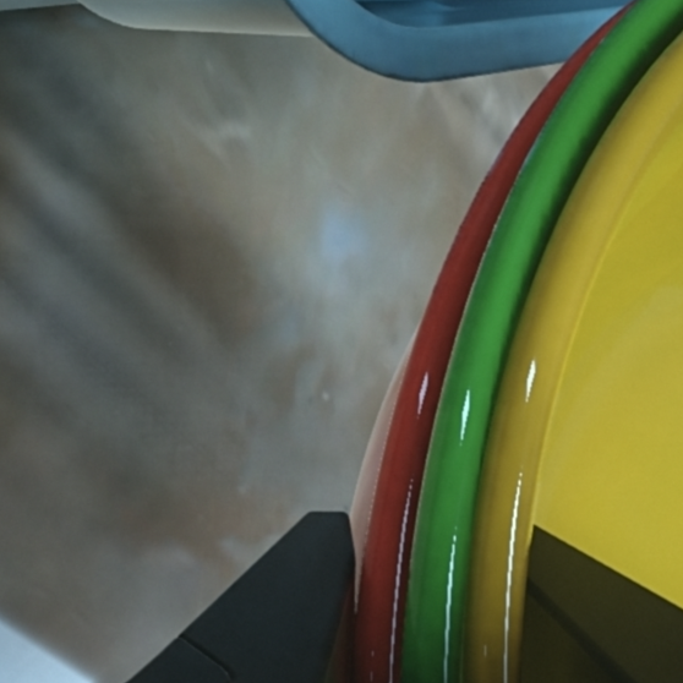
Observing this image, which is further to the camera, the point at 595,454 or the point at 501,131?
the point at 501,131

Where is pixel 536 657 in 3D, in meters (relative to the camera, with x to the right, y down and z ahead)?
(0.015, 0.024, 0.085)

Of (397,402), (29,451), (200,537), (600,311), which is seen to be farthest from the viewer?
(200,537)

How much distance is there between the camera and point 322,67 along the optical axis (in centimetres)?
33.6

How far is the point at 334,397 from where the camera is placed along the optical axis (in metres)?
0.329

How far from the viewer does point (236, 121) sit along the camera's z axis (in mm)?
314

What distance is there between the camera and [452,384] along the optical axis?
0.270ft

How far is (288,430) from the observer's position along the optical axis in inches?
12.49

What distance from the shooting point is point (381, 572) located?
8.9 cm

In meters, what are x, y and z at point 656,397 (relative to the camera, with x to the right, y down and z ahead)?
(0.040, 0.007, 0.144)

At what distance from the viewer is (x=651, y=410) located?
14.3 cm

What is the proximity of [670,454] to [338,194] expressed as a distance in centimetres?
20.4

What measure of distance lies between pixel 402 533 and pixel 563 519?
0.164 ft

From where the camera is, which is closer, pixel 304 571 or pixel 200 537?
pixel 304 571

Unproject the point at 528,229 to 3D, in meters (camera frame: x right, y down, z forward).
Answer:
(0.014, -0.009, 0.086)

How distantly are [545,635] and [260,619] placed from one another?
2.2 cm

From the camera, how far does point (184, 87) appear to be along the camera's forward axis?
0.998 feet

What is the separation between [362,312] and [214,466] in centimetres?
7.0

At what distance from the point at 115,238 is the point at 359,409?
0.304ft

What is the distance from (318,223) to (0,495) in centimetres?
12.4

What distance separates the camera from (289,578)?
87 mm

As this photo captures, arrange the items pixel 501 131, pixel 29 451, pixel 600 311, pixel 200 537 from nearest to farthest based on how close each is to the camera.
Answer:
1. pixel 600 311
2. pixel 29 451
3. pixel 200 537
4. pixel 501 131

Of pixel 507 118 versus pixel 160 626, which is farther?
pixel 507 118
